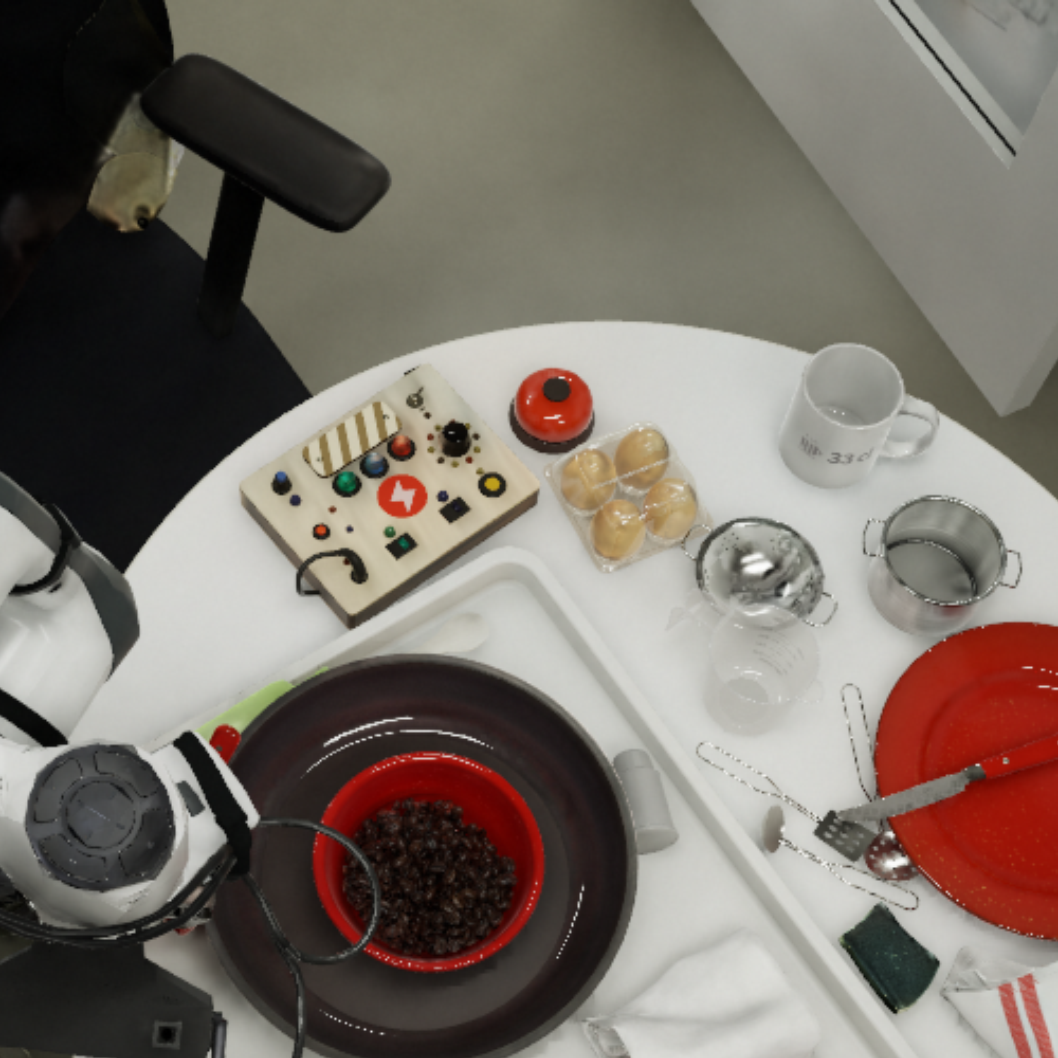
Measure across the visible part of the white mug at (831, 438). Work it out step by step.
Actual size ≈ 12.0 cm
Opposite edges: (793, 475), (899, 374)
Size in pixels = √((899 - 793)² + (475 - 374)²) = 146 px
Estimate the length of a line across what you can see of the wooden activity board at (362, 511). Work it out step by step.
Actual size ≈ 19.8 cm
Opposite edges: (290, 561), (487, 425)
Size in pixels = √((487 - 290)² + (561 - 425)²) = 239 px
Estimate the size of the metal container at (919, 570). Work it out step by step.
Actual size ≈ 11.1 cm
Opposite edges: (874, 604), (989, 518)
Size in pixels = √((989 - 874)² + (604 - 518)²) = 144 px
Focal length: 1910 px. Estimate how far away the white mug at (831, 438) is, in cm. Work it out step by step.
Distance from the camera = focal length × actual size / size in pixels = 1910 × 12.0 / 146 = 157.0 cm
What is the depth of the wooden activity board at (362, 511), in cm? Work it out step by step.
Distance from the camera = focal length × actual size / size in pixels = 1910 × 19.8 / 239 = 158.2 cm
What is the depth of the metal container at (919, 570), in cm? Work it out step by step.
Distance from the camera = focal length × actual size / size in pixels = 1910 × 11.1 / 144 = 147.2 cm
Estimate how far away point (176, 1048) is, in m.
1.032
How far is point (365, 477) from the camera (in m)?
1.521
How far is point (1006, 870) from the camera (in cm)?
142.5
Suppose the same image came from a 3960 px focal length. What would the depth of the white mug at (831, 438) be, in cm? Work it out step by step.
Distance from the camera = focal length × actual size / size in pixels = 3960 × 12.0 / 146 = 325.5 cm
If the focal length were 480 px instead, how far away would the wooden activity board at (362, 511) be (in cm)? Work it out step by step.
Distance from the camera = focal length × actual size / size in pixels = 480 × 19.8 / 239 = 39.8 cm
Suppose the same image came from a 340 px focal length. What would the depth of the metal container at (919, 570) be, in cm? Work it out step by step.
Distance from the camera = focal length × actual size / size in pixels = 340 × 11.1 / 144 = 26.2 cm
